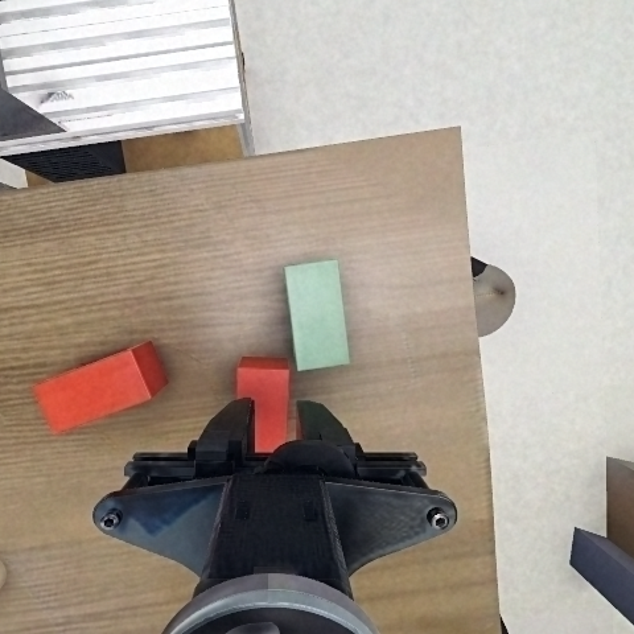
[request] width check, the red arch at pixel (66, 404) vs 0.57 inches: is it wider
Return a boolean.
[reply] True
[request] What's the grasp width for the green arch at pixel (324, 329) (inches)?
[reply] It measures about 1.2 inches.
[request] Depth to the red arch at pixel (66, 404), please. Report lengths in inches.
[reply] The depth is 7.5 inches.
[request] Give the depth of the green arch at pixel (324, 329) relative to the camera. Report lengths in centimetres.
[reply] I'd estimate 18.7 centimetres.
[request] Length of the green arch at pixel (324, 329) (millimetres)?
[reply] It's about 58 millimetres long.
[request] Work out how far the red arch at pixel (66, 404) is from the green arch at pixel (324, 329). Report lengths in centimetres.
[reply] Somewhere around 15.0 centimetres.
